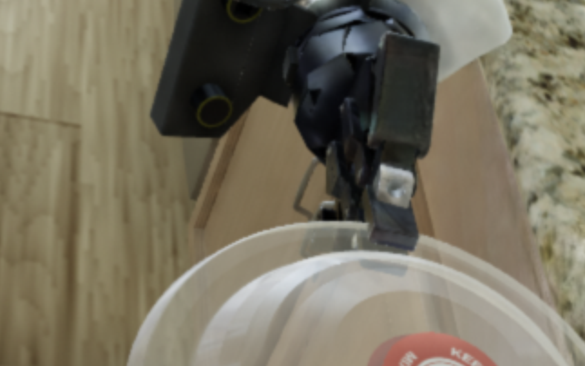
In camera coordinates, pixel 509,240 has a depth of 0.86 m.
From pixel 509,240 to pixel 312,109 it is 0.22 m.
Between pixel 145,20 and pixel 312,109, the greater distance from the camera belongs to pixel 145,20.
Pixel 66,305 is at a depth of 1.80 m.
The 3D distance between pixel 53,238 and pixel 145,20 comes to 0.56 m.
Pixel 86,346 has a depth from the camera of 1.76 m.
